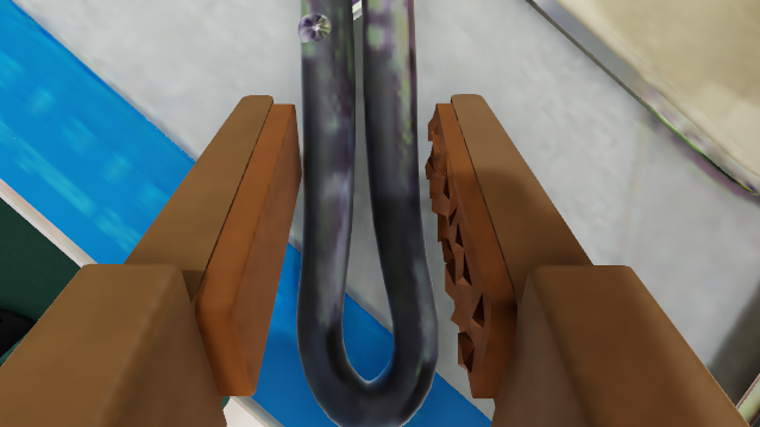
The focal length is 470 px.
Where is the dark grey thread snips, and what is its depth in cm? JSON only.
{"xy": [394, 45], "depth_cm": 6.7}
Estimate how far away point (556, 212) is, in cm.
4.3
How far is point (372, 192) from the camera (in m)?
0.07
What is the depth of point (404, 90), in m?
0.07
